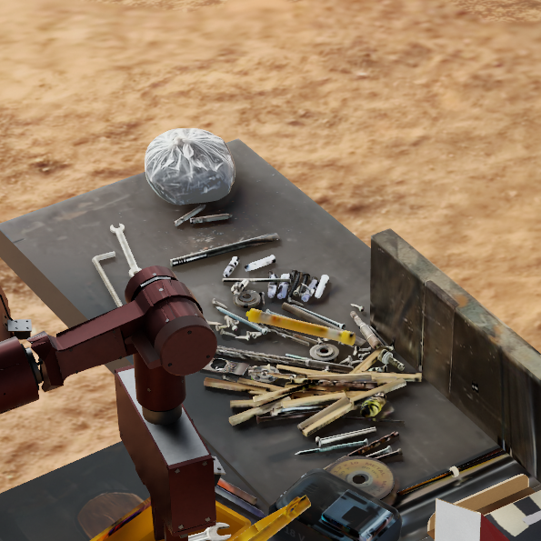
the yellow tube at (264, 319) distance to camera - 2.61 metres.
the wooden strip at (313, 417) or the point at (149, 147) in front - The wooden strip at (313, 417).
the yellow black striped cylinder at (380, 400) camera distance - 2.49 metres.
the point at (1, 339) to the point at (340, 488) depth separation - 0.99 metres.
